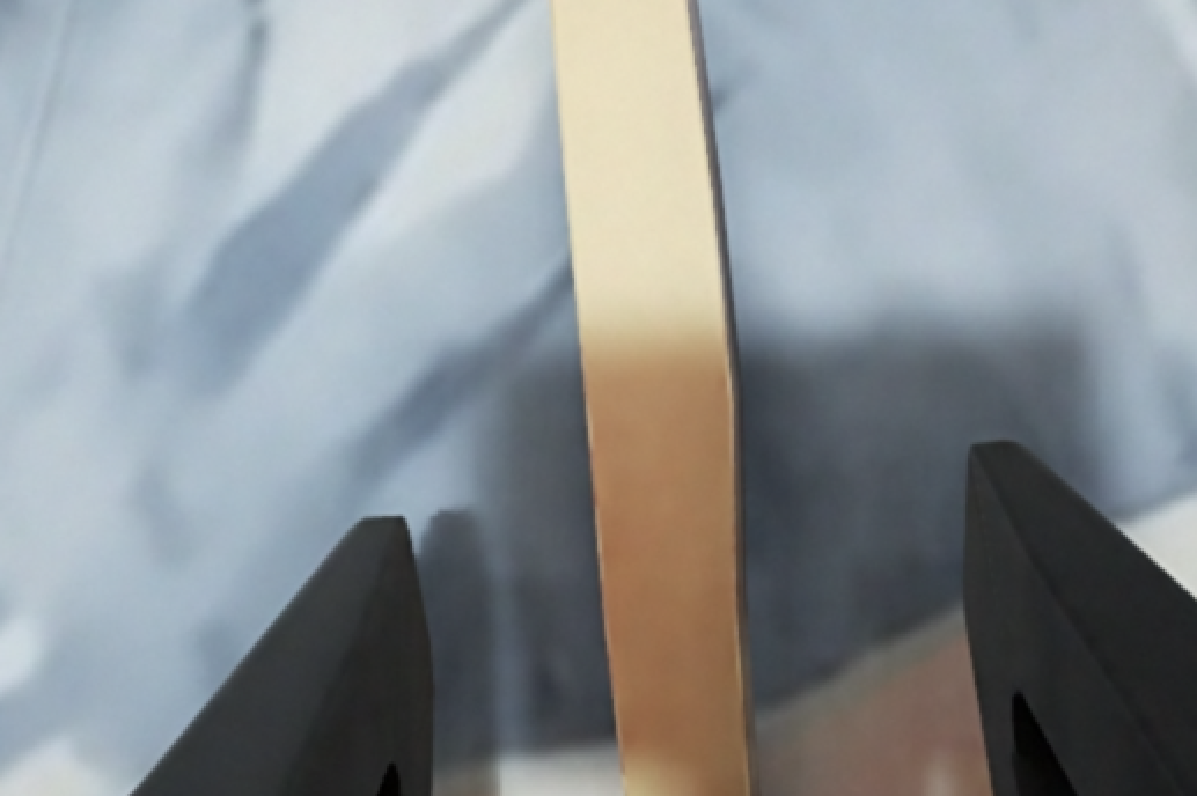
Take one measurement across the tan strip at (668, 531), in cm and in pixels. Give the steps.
Actual size ≈ 1.1 cm
Opposite edges: (597, 538), (745, 525)
Apparent size = √((745 − 597)² + (538 − 525)²) = 149 px
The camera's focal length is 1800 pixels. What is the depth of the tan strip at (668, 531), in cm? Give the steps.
Distance = focal length × actual size ÷ apparent size = 1800 × 1.1 ÷ 149 = 13.3 cm
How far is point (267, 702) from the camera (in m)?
0.09
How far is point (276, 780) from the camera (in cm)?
8.0
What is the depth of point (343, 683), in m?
0.09
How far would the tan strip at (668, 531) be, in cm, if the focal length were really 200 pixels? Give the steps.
Distance = focal length × actual size ÷ apparent size = 200 × 1.1 ÷ 149 = 1.5 cm
